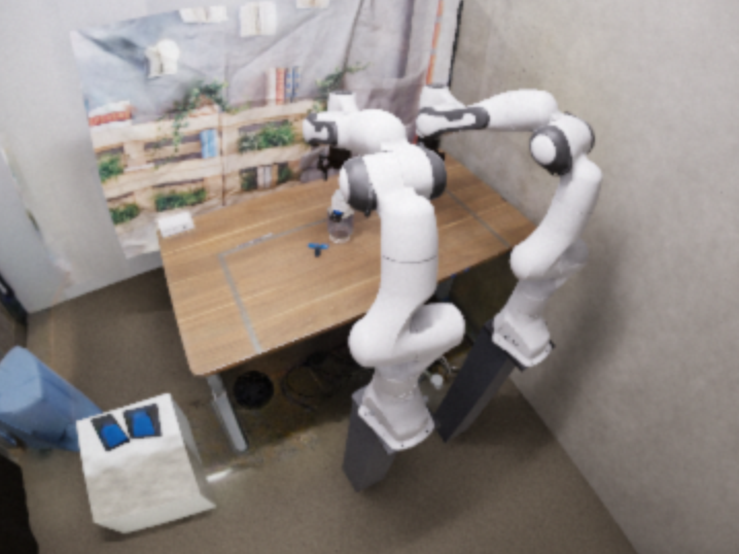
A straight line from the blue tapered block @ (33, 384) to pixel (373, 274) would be 5.5 ft long.
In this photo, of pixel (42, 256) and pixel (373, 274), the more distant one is pixel (42, 256).
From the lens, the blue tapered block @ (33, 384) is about 4.6 ft away.
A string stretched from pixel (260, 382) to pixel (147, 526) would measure 3.0 ft.
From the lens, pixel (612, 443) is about 5.1 ft away.
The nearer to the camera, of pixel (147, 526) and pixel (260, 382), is pixel (147, 526).
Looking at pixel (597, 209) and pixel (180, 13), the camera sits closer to pixel (180, 13).
